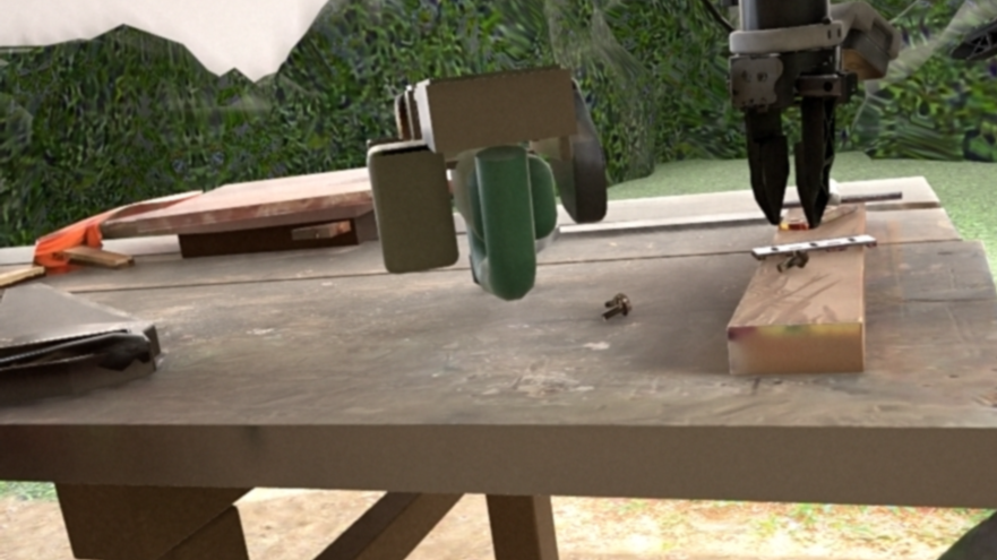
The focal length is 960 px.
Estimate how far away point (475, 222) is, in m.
0.590
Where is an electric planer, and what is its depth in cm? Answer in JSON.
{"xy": [491, 162], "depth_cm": 53.2}
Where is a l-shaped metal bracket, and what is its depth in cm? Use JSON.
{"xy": [618, 225], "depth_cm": 94.2}
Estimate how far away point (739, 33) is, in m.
0.527
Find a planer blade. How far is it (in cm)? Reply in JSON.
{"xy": [809, 246], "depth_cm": 61.3}
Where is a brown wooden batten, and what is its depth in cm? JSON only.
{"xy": [814, 298], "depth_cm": 50.3}
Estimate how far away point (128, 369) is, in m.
0.596
